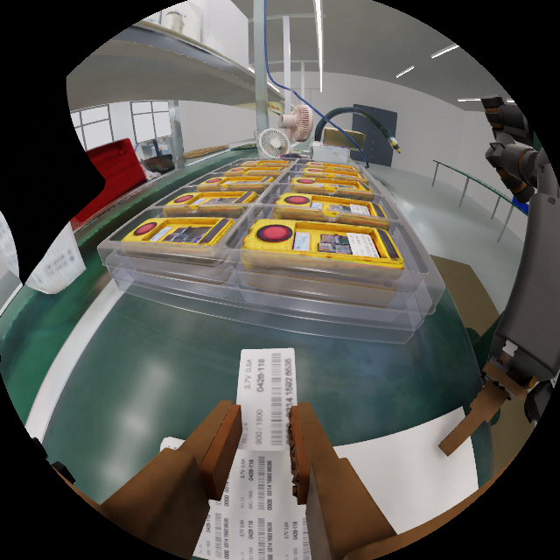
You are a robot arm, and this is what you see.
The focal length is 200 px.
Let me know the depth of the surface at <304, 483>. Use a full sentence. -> The z-distance from the camera to the surface at <304, 483> is 2.5 centimetres.
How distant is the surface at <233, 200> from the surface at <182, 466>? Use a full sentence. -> The straight-line distance between the surface at <182, 466> and the surface at <233, 200> is 28.6 centimetres.
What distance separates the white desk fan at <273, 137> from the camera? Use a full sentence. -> The range from the camera to the white desk fan at <273, 137> is 64.4 centimetres.
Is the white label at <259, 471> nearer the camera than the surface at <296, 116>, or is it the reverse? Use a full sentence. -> Between the surface at <296, 116> and the white label at <259, 471>, the nearer to the camera turns out to be the white label at <259, 471>.
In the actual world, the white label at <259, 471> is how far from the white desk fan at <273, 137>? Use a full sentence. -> The white label at <259, 471> and the white desk fan at <273, 137> are 86.6 centimetres apart.
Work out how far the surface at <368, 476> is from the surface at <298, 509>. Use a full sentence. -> The distance from the surface at <368, 476> to the surface at <298, 509> is 4.9 centimetres.
